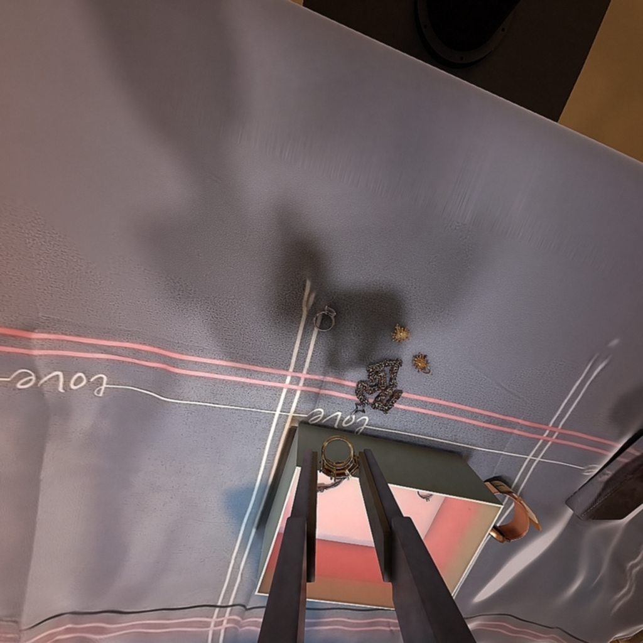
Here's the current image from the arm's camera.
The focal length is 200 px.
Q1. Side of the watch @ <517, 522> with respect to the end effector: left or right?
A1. Right for the watch @ <517, 522>.

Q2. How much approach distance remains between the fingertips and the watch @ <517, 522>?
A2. Close to 5.0 inches.

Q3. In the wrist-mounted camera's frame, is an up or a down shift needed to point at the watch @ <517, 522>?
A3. The gripper should go down.

